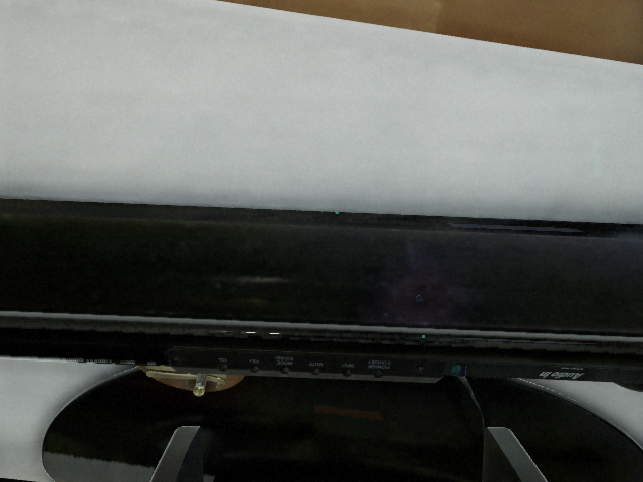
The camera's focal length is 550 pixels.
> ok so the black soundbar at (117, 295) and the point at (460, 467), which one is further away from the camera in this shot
point at (460, 467)
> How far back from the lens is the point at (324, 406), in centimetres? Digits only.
32.6
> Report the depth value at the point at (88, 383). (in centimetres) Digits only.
33.5
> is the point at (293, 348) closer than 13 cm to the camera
No.
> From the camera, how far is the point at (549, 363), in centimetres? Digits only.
22.3
